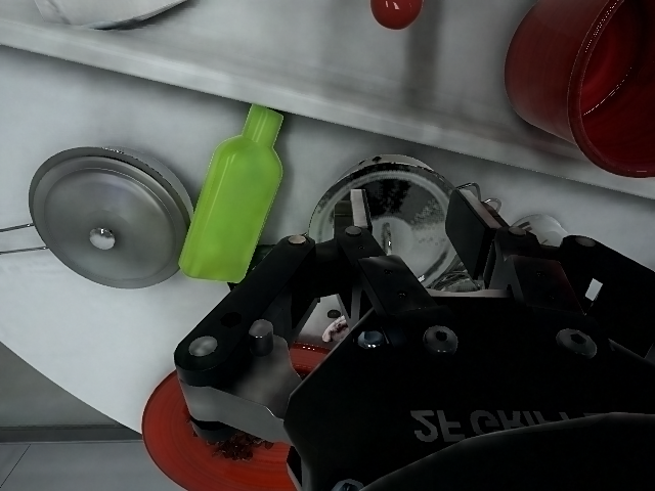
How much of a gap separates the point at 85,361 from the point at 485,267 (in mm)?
359

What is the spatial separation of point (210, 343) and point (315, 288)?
47mm

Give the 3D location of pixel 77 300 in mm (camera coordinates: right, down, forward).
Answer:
(-204, 45, 306)

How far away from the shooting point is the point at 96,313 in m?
0.313

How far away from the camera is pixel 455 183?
10.34 inches

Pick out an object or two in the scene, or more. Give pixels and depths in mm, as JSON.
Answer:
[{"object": "steel lidded pot", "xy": [156, 172], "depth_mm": 225}]

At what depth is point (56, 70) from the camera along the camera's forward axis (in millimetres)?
222

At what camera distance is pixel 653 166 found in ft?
0.560

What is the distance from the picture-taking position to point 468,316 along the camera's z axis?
0.090m

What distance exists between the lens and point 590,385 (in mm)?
66

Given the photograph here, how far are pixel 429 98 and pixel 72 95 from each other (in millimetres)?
218

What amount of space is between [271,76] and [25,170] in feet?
0.600

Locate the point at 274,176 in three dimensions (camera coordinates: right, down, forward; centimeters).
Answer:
(-3.3, -4.3, 23.3)

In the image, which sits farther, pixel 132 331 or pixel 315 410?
pixel 132 331

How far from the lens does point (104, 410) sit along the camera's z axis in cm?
37.3

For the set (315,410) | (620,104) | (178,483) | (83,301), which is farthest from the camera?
(178,483)

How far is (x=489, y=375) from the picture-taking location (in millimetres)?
75

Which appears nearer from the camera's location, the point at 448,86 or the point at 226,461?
the point at 448,86
